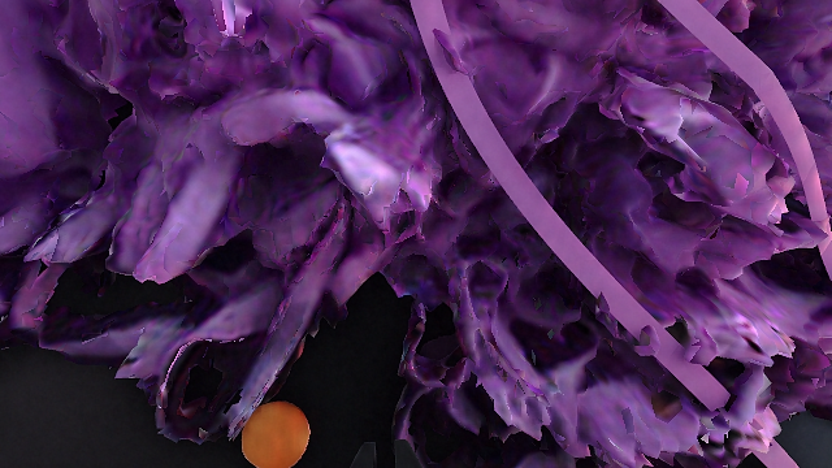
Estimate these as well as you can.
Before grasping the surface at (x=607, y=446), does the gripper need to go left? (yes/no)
no
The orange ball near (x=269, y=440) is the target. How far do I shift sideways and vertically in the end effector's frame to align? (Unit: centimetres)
left: 3.7 cm and down: 1.5 cm
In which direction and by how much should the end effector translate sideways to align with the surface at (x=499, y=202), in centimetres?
right: 4.2 cm
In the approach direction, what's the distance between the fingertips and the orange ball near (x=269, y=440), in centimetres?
about 2.7 cm
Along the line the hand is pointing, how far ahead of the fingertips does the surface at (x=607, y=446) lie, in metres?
about 0.008 m
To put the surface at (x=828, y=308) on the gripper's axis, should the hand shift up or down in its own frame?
up
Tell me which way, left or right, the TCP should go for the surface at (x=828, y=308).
right
